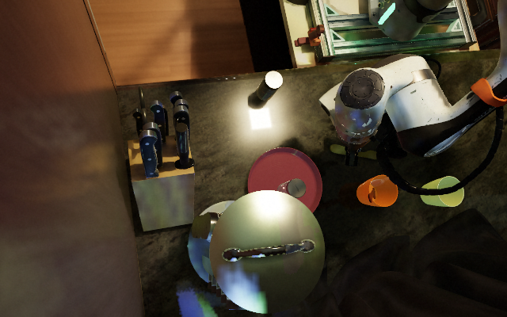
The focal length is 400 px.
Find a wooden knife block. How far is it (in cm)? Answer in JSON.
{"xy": [161, 211], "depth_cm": 80.7}
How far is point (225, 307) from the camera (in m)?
0.89
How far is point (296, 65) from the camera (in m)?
1.09
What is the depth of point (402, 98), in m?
0.66
